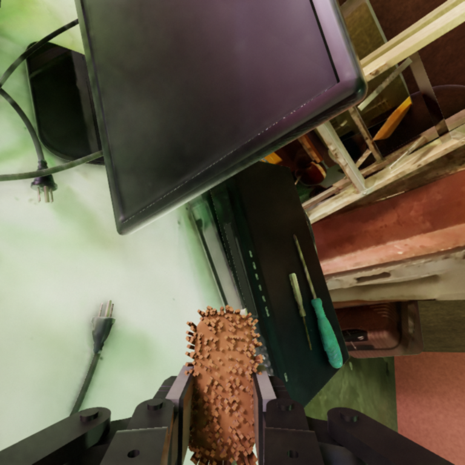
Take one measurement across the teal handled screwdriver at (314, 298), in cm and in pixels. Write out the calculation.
True size ≈ 25.4 cm
Endpoints: (293, 234), (338, 368)
Size in pixels = √((338 − 293)² + (368 − 234)²) = 141 px
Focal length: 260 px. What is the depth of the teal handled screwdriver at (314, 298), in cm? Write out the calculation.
Distance from the camera = focal length × true size / size in pixels = 260 × 25.4 / 141 = 46.8 cm
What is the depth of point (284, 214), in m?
0.526
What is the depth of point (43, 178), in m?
0.306
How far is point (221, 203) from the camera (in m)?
0.431
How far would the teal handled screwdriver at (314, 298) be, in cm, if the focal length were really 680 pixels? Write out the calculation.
Distance from the camera = focal length × true size / size in pixels = 680 × 25.4 / 141 = 122.5 cm
